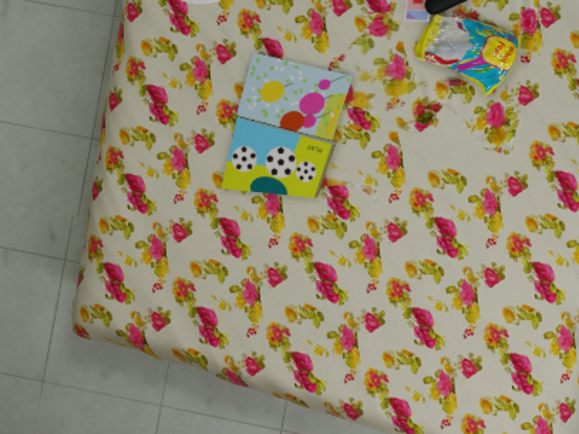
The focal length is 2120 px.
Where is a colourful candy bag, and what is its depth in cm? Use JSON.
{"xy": [481, 50], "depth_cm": 461.5}
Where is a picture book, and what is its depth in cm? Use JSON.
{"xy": [282, 162], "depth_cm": 472.3}
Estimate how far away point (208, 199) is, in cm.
476.0
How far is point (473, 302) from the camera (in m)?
4.67
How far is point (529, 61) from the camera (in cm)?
463.8
